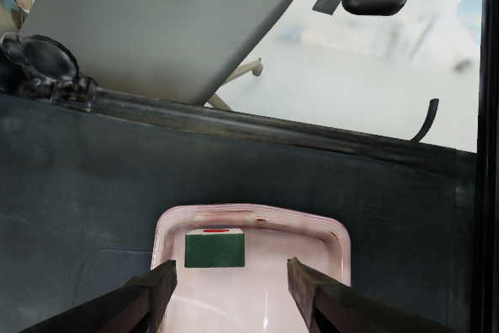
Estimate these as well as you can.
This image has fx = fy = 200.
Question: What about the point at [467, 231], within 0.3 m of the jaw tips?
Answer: Yes.

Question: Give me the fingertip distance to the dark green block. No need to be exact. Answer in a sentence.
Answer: The straight-line distance between the gripper tips and the dark green block is 0.01 m.

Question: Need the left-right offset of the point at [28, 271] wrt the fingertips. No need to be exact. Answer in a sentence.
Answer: The side-to-side move that centers the gripper on the point at [28, 271] is 0.16 m left.

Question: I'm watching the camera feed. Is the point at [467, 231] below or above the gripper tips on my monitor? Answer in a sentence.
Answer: In the photo, the point at [467, 231] is above the gripper tips.

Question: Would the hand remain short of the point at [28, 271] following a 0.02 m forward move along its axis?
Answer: Yes.

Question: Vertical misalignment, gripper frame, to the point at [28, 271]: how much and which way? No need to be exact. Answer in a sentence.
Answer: For the arm to point straight at the point at [28, 271], its up/down shift in the gripper's own frame is 0.03 m down.

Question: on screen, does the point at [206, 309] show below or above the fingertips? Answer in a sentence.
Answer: In the camera image, the point at [206, 309] is below the fingertips.

